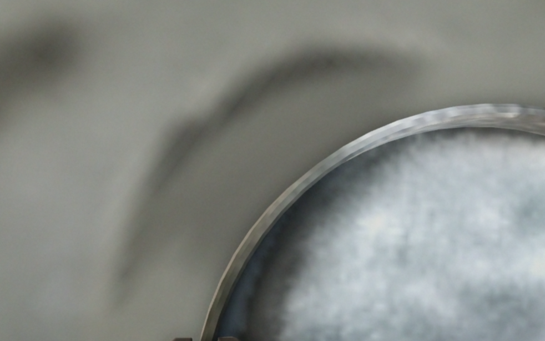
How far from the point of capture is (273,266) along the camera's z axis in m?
0.12

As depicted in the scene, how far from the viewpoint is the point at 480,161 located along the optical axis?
12.4 cm

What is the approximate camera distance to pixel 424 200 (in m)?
0.12

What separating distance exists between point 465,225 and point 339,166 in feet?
0.07

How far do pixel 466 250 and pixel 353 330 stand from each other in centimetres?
2.2

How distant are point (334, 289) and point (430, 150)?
0.090 ft

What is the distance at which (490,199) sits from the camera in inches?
4.87

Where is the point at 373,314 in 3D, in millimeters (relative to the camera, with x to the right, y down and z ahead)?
(16, 23, 121)

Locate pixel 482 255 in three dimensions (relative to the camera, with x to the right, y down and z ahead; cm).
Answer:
(3.4, 1.4, 12.3)

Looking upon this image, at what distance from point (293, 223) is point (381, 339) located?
0.075 feet

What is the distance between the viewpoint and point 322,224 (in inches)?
4.78

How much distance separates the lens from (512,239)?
123 mm

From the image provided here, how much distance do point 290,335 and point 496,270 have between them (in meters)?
0.04

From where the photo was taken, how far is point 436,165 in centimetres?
12.4

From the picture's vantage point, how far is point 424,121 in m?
0.11

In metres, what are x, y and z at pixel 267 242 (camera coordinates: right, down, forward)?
(-0.001, 0.012, 0.120)

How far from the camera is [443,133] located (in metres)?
0.12

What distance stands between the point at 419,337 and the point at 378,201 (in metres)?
0.02
